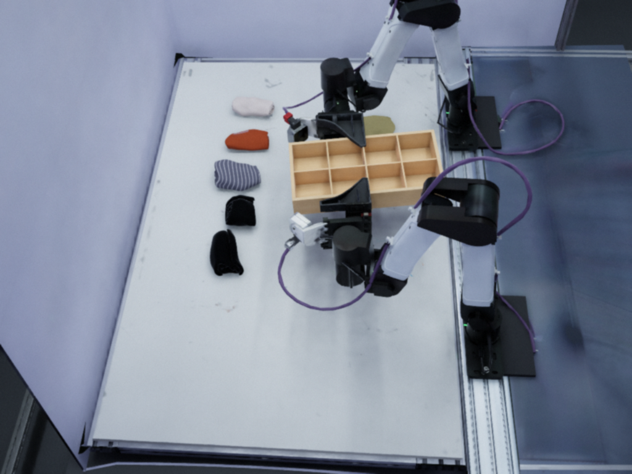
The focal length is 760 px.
the striped rolled cloth located at (242,177) depth (from camera) (meters)	1.75
the black rolled cloth located at (226,263) depth (from camera) (meters)	1.60
the rust-red rolled cloth located at (255,137) depth (from camera) (meters)	1.84
the surface at (252,335) depth (from camera) (meters)	1.54
the pale rolled cloth located at (241,102) depth (from camera) (meters)	1.91
the surface at (429,42) depth (from camera) (meters)	2.04
camera-to-surface at (129,63) distance (meters)	1.69
